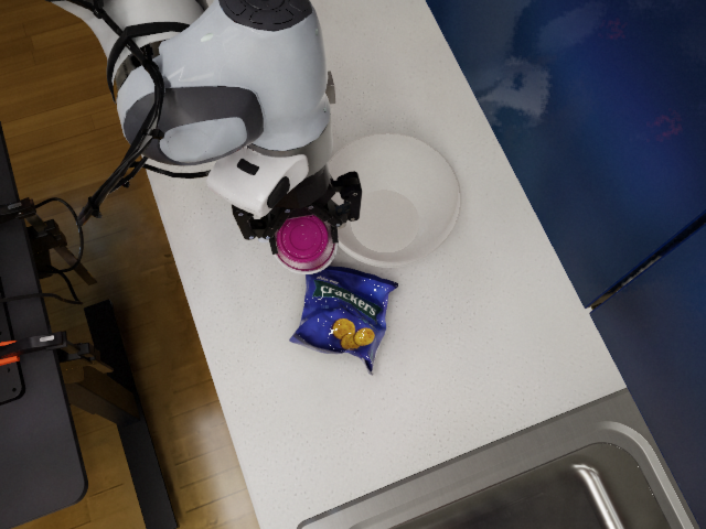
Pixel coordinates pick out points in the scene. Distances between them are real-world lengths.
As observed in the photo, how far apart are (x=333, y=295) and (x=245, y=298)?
0.433 ft

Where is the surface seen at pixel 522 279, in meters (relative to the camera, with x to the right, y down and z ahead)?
(0.248, 0.022, 1.006)

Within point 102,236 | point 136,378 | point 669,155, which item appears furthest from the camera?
point 102,236

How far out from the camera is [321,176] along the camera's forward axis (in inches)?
27.02

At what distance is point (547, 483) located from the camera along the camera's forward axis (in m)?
1.03

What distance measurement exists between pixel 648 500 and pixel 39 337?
82.5 cm

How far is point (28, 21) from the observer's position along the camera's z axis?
7.117 feet

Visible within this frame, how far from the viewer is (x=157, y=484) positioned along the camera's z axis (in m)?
1.64

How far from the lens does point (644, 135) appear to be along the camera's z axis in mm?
287

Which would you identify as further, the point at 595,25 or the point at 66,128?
the point at 66,128

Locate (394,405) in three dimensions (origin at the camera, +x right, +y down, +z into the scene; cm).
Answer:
(5.6, 19.2, 93.5)

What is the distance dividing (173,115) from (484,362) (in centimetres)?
59.6

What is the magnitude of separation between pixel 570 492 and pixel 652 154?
0.86 m

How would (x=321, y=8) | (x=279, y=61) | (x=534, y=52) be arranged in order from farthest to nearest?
(x=321, y=8)
(x=279, y=61)
(x=534, y=52)

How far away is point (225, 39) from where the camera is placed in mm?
515

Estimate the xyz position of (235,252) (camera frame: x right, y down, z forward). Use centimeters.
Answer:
(-17.2, -1.7, 100.2)

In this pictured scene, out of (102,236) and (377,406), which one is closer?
(377,406)

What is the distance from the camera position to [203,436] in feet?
5.74

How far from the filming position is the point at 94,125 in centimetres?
204.9

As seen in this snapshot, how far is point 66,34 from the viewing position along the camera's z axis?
2.16 m

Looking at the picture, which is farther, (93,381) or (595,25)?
(93,381)

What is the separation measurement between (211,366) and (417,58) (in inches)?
23.56
